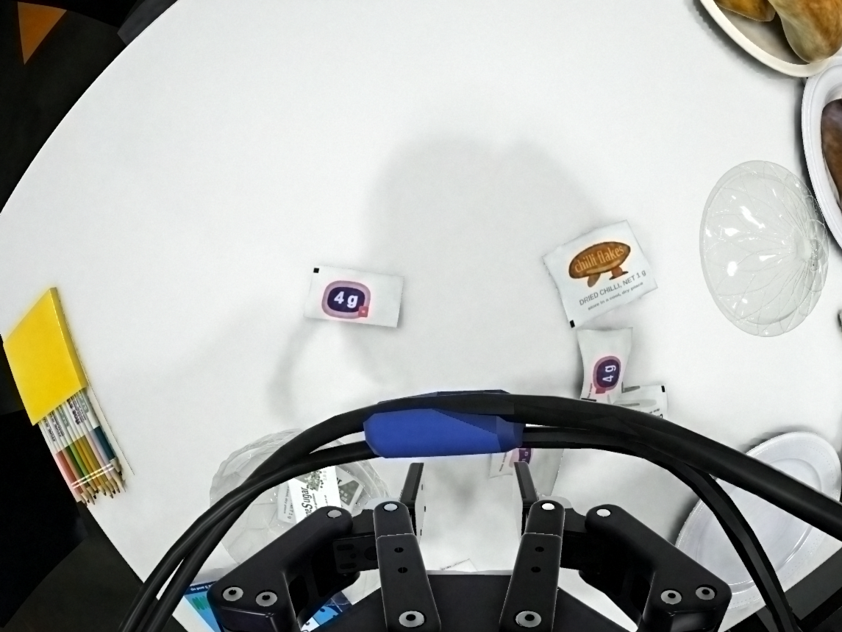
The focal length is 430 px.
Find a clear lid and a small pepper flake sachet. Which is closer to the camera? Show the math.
Clear lid: pixel (772, 233), depth ≈ 21.8 cm
Small pepper flake sachet: pixel (607, 273), depth ≈ 25.2 cm
Comparison: 21.8 < 25.2
Closer: clear lid
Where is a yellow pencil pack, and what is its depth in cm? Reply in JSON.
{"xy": [31, 360], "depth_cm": 25.4}
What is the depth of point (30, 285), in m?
0.250
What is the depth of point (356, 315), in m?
0.256
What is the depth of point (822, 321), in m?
0.261
